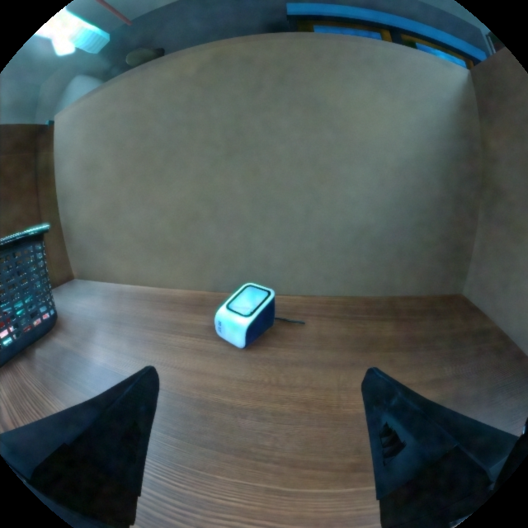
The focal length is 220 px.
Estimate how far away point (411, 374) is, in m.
0.307
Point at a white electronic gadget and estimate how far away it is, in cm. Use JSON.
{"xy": [255, 313], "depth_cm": 42.3}
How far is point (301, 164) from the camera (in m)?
0.518
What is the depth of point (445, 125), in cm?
40.0
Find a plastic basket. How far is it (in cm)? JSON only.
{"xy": [35, 334], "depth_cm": 34.2}
